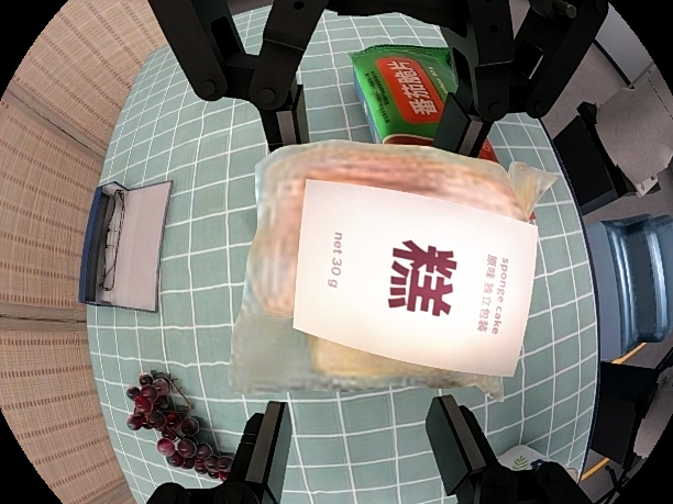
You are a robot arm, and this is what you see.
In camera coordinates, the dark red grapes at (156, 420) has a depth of 6.7 in.
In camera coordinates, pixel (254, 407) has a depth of 8.1 in.
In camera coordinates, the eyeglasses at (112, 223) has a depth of 9.5 in.
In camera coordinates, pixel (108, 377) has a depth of 8.5 in.
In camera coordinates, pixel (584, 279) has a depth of 7.9 in.
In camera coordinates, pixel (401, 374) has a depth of 3.8 in.
